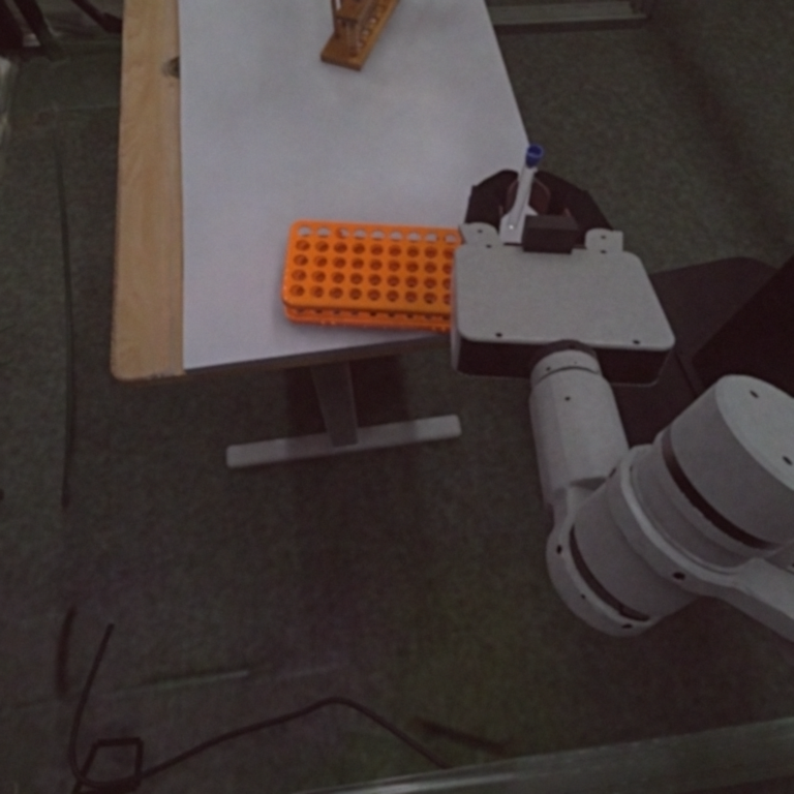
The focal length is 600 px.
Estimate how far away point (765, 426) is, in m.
0.234
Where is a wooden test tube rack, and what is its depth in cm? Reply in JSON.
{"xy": [341, 49], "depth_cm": 92.3}
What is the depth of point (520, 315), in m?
0.438
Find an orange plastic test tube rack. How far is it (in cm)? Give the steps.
Location: (341, 251)
Endpoints: (367, 327), (373, 224)
Size in the image = √((373 - 367)² + (327 - 224)²) = 103 px
Actual size ≈ 13.1 cm
Depth = focal length × actual size / size in the image = 600 × 13.1 / 103 = 76.3 cm
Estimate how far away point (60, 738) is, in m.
1.069
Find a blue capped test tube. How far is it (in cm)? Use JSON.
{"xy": [514, 222], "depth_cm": 66.6}
